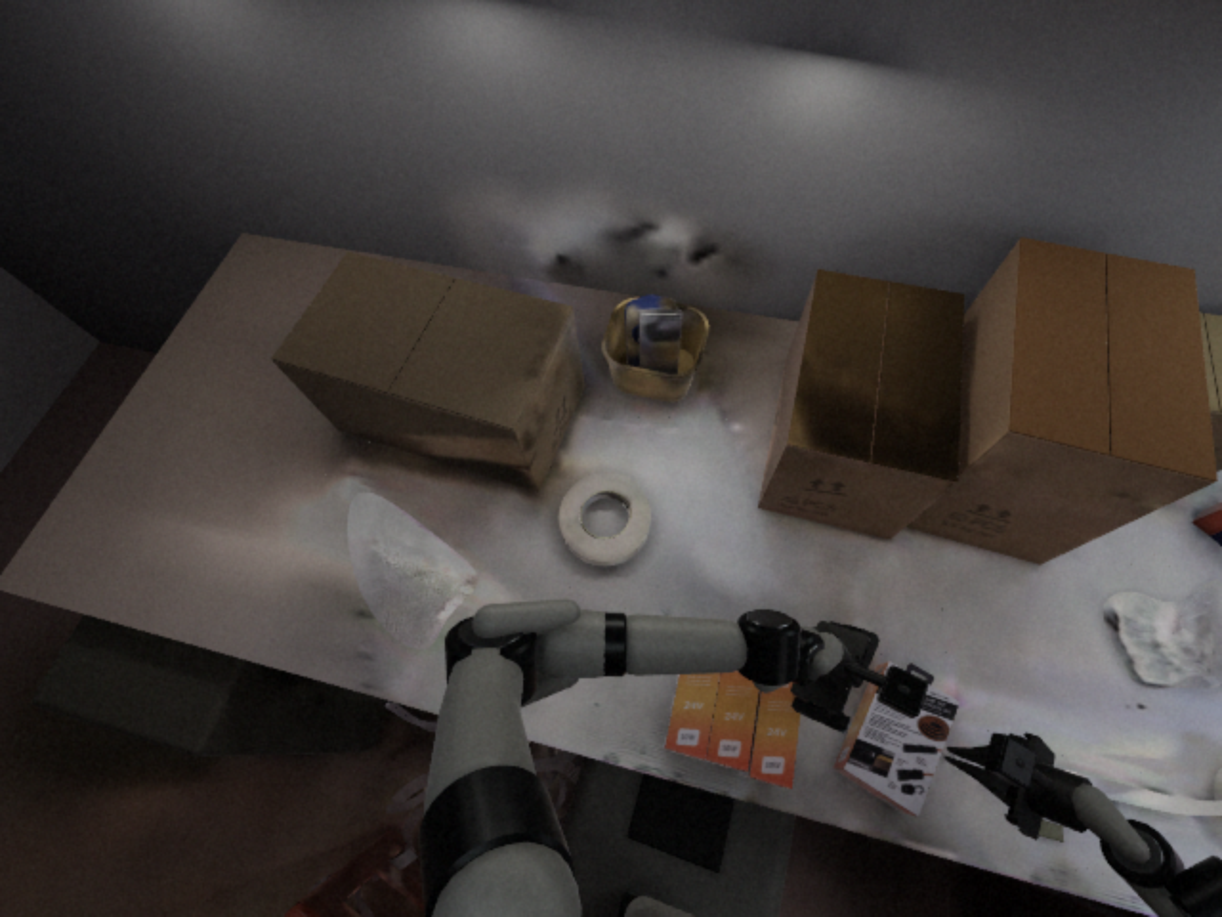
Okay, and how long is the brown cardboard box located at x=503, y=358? About 18.8 in.
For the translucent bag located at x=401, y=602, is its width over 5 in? Yep
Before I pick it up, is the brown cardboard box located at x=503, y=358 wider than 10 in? Yep
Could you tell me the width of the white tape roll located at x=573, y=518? 6.2 in wide.
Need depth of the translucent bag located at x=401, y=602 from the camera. Its depth is about 38.7 in.
